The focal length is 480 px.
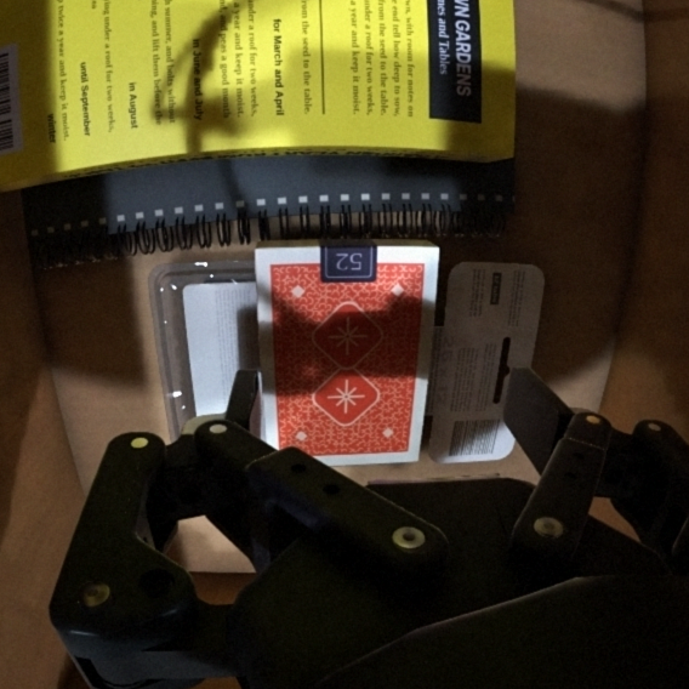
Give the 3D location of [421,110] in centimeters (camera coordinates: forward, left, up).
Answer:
(15.4, -2.8, 8.2)

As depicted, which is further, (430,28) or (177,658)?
(430,28)

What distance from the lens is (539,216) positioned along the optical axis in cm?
21.5

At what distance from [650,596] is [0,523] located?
215mm

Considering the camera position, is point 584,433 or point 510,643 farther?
point 584,433

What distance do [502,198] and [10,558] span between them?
26.5cm

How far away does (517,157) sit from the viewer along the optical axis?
8.02 inches

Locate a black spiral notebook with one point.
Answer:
[432, 183]

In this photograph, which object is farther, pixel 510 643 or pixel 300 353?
pixel 300 353

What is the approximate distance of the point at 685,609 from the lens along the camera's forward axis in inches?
1.37

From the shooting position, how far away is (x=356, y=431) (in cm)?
19.4

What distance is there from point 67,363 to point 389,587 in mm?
209

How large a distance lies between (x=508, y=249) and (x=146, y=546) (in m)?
0.202

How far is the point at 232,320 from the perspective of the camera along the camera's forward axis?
0.195 metres

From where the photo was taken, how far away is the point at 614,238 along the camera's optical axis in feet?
0.731

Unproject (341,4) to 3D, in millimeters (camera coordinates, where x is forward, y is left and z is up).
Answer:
(136, -1, 116)

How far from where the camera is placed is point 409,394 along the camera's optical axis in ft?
0.624

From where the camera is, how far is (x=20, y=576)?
0.162 m
